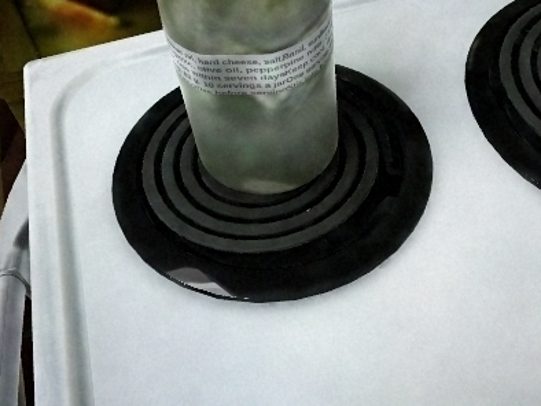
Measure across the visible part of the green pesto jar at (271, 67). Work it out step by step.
Actual span ≈ 7.9 cm
Endpoints: (178, 80), (334, 59)
Span in pixels = √((334 - 178)² + (80 - 59)²) = 157 px
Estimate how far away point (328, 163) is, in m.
0.393
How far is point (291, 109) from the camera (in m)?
0.333
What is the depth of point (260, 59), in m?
0.306
